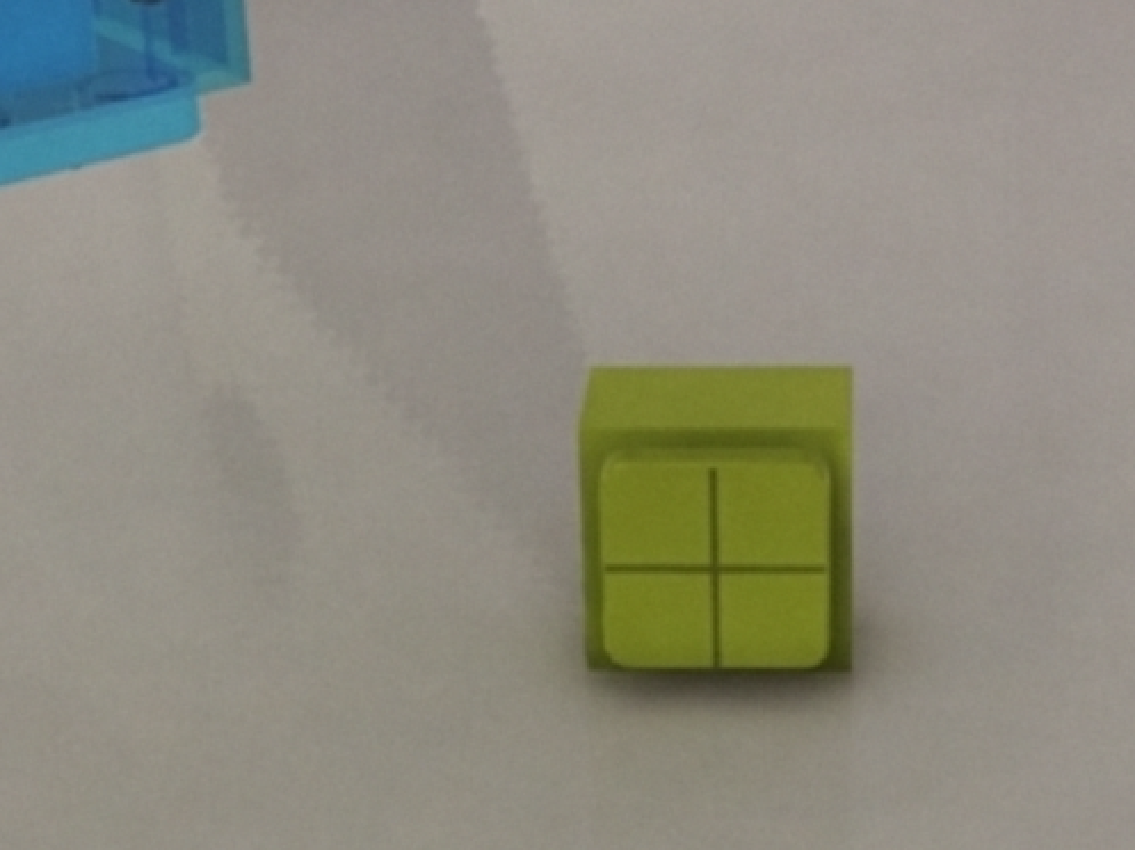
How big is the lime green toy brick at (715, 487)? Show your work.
Real size ≈ 3.7 cm
Edge pixels: (715, 366), (715, 671)
Apparent size = 671 − 366 = 305 px
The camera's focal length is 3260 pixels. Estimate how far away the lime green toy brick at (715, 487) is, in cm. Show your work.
Distance = focal length × real size ÷ apparent size = 3260 × 3.7 ÷ 305 = 39.5 cm
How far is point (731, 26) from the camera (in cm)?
64.5
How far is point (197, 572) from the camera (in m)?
0.421
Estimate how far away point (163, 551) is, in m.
0.427
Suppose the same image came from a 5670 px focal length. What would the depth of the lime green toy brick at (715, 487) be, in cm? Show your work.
Distance = focal length × real size ÷ apparent size = 5670 × 3.7 ÷ 305 = 68.8 cm
